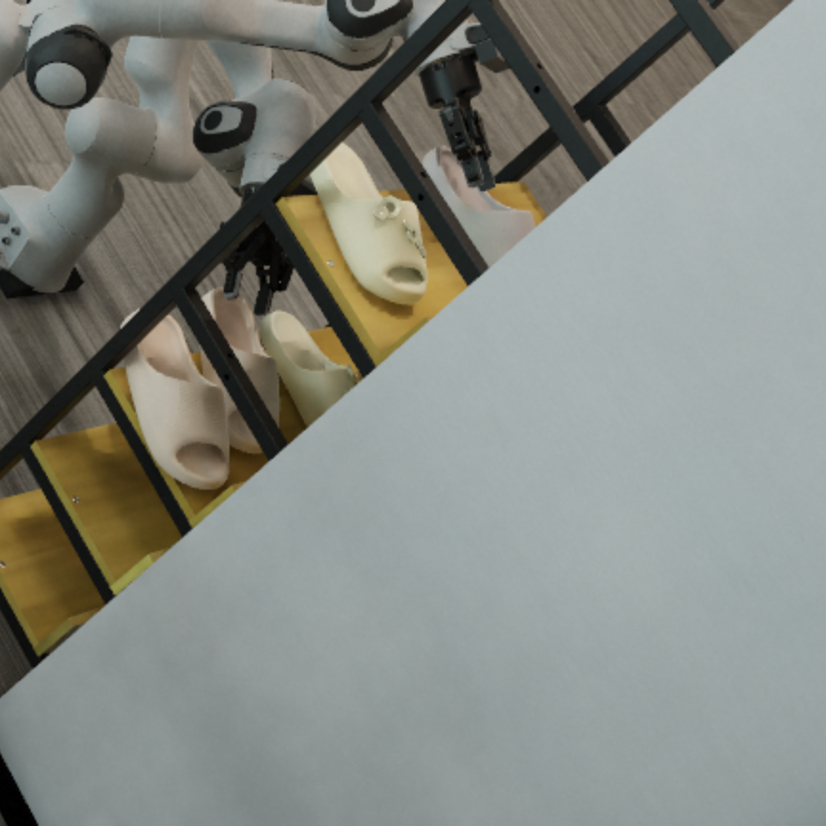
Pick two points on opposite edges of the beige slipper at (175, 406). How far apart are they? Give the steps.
Actual size ≈ 11.7 cm
Opposite edges: (137, 417), (223, 393)
Size in the image = sqrt((223 - 137)^2 + (417 - 393)^2) = 89 px
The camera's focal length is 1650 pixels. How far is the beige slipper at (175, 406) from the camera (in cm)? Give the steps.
Depth = focal length * actual size / size in the image = 1650 * 11.7 / 89 = 216.9 cm
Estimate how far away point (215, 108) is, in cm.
239.4
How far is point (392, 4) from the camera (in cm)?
212.5
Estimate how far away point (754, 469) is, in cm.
154.5
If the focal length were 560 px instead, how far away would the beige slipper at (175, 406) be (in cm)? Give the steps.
Depth = focal length * actual size / size in the image = 560 * 11.7 / 89 = 73.6 cm
